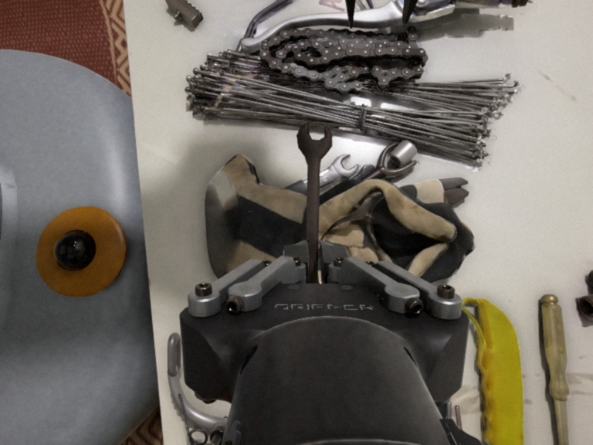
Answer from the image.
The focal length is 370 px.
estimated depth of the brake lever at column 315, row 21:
36 cm
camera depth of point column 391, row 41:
37 cm
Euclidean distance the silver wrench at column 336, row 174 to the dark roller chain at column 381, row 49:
12 cm
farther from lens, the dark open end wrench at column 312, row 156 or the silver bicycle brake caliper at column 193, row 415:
the silver bicycle brake caliper
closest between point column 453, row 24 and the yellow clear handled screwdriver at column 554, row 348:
the yellow clear handled screwdriver at column 554, row 348
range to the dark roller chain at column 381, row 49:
34 cm
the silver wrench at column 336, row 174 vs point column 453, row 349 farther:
the silver wrench at column 336, row 174
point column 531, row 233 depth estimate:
34 cm
